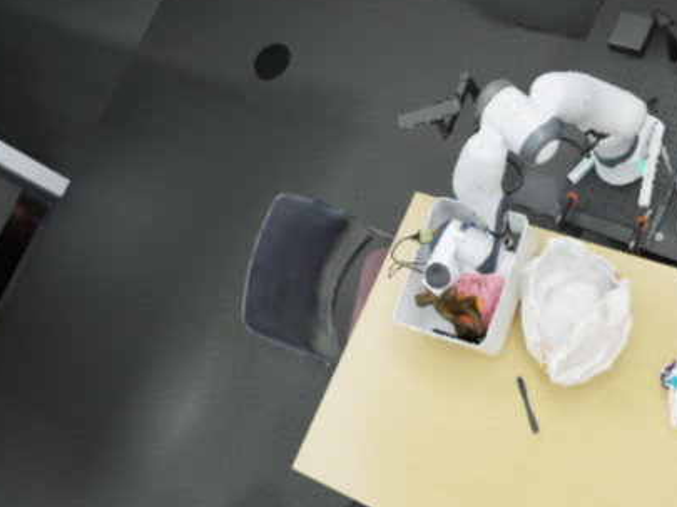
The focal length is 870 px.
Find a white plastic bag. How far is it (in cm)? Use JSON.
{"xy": [559, 317], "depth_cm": 239.3}
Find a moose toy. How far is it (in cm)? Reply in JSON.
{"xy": [450, 297], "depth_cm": 248.6}
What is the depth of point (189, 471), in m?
3.862
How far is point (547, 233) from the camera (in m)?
2.485
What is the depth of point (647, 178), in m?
2.423
